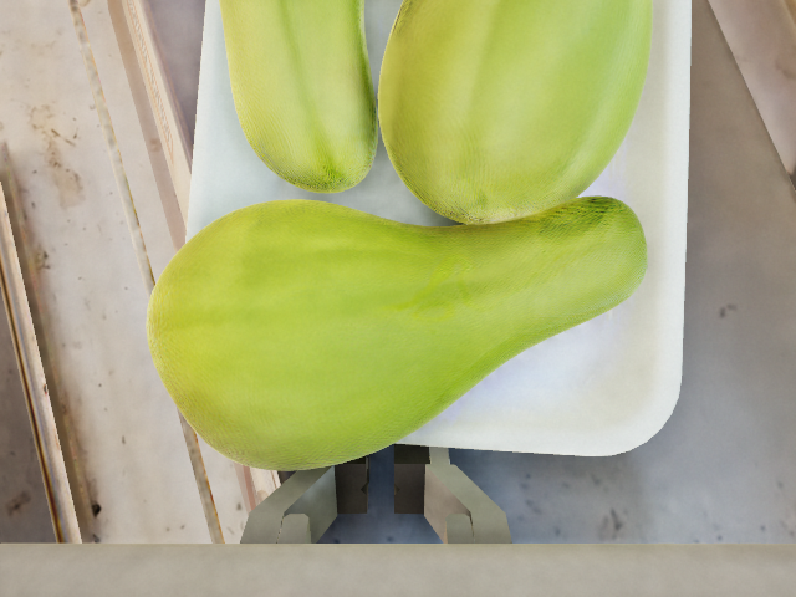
> On which side, left or right, of the fingers is the light green chayote near column 292, row 85?
left
> how far forward along the approach axis is the light green chayote near column 292, row 85 relative to the finger tips
11 millimeters
